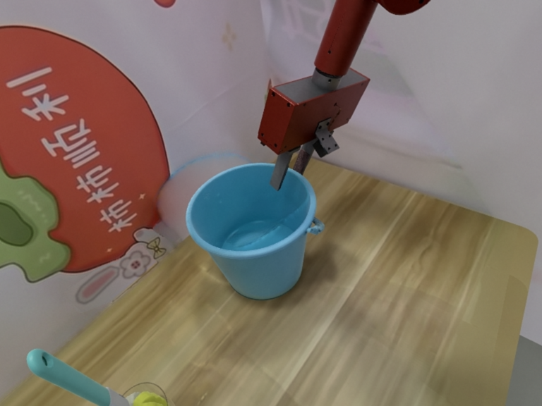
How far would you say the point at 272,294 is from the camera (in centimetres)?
52.4

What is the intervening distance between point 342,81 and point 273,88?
11.1 centimetres

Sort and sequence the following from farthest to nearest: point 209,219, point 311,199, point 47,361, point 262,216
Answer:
point 262,216 > point 209,219 > point 311,199 > point 47,361

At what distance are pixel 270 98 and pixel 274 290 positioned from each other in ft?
1.03

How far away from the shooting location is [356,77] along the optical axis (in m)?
0.43

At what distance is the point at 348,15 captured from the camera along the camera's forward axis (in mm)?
323

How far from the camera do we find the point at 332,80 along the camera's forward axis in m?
0.38

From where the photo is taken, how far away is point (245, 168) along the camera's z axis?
538 millimetres

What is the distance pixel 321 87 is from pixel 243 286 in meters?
0.33

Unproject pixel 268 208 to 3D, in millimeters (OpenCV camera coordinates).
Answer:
(-5, 12, 592)

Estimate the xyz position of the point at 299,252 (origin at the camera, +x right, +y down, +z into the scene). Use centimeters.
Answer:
(4.4, 7.9, 47.7)

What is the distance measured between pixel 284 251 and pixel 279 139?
0.16 metres

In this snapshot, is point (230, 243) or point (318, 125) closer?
point (318, 125)

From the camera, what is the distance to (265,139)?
399mm

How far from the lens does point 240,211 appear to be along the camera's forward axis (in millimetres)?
588

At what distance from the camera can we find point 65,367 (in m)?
0.24

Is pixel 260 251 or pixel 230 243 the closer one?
pixel 260 251
